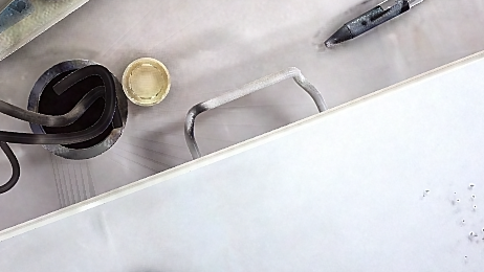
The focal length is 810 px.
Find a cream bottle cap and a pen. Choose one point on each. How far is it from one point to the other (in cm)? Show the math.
Cream bottle cap: pixel (143, 77), depth ≈ 52.9 cm
Pen: pixel (397, 7), depth ≈ 53.0 cm
Gap across the image ≈ 17.2 cm
Depth gap = 53.0 - 52.9 = 0.1 cm
Distance = √(gap across the image² + depth gap²) = √(17.2² + 0.1²) = 17.2 cm
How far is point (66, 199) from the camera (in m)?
0.524
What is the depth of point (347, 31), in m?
0.528
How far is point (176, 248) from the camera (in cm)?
46.8
